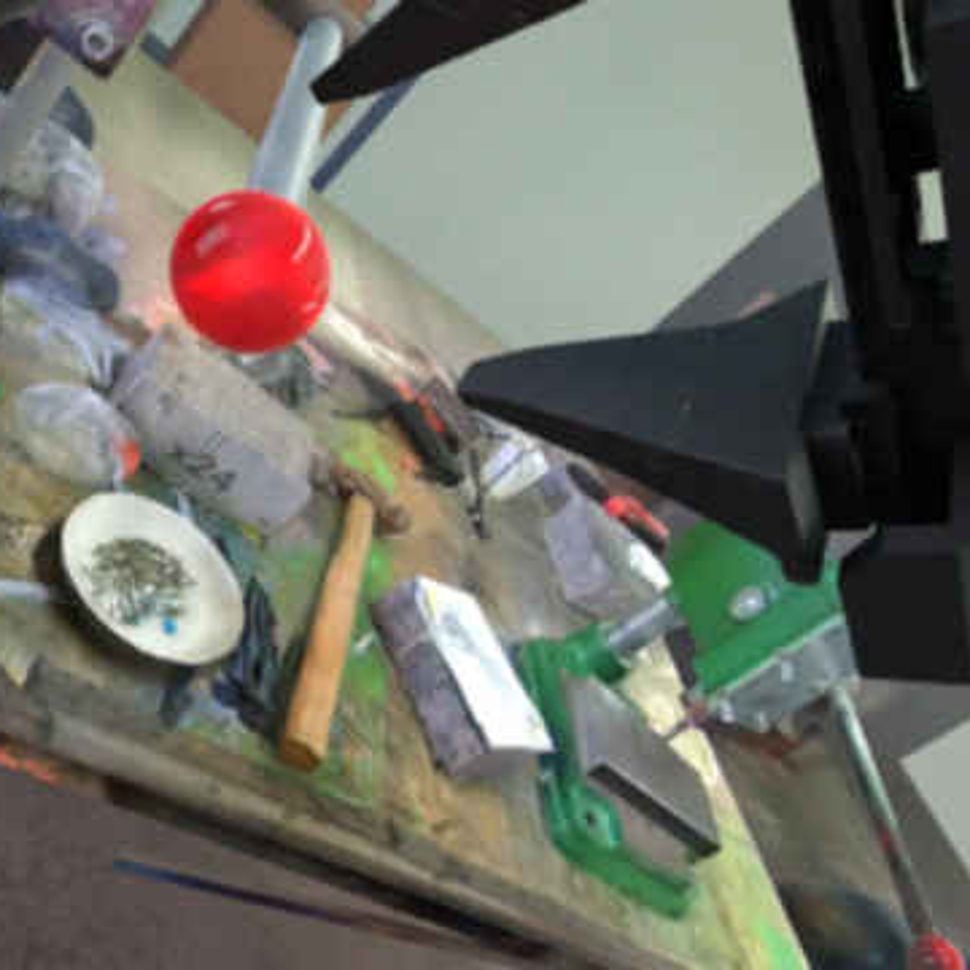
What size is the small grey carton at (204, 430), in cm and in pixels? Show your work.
Physical size ≈ 15.4 cm
Edges: (124, 370), (304, 505)
Apparent size = √((304 − 124)² + (505 − 370)²) = 225 px
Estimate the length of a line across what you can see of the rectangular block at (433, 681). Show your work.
Physical size ≈ 15.5 cm
Edges: (376, 601), (499, 772)
Apparent size = √((499 − 376)² + (772 − 601)²) = 211 px
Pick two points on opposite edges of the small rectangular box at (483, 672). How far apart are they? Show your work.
Physical size ≈ 14.4 cm
Edges: (438, 582), (521, 748)
Apparent size = √((521 − 438)² + (748 − 582)²) = 186 px
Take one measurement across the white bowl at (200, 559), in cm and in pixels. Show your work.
Physical size ≈ 12.1 cm
Edges: (75, 505), (224, 654)
Apparent size = √((224 − 75)² + (654 − 505)²) = 211 px
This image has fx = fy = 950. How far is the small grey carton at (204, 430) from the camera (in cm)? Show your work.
Distance = focal length × physical size / apparent size = 950 × 15.4 / 225 = 65.0 cm
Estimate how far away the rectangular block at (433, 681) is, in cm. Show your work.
Distance = focal length × physical size / apparent size = 950 × 15.5 / 211 = 69.8 cm
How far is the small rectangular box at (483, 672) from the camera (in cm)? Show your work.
Distance = focal length × physical size / apparent size = 950 × 14.4 / 186 = 73.5 cm
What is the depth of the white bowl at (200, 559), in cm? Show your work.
Distance = focal length × physical size / apparent size = 950 × 12.1 / 211 = 54.5 cm
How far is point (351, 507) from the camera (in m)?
0.777
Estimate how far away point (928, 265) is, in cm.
14.7
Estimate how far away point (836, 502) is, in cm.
16.8
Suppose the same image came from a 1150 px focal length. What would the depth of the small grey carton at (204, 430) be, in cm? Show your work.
Distance = focal length × physical size / apparent size = 1150 × 15.4 / 225 = 78.7 cm
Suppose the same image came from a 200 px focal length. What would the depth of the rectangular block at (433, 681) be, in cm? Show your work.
Distance = focal length × physical size / apparent size = 200 × 15.5 / 211 = 14.7 cm
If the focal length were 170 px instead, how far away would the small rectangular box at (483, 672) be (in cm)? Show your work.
Distance = focal length × physical size / apparent size = 170 × 14.4 / 186 = 13.2 cm
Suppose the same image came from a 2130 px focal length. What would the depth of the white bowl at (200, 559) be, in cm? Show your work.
Distance = focal length × physical size / apparent size = 2130 × 12.1 / 211 = 122.1 cm
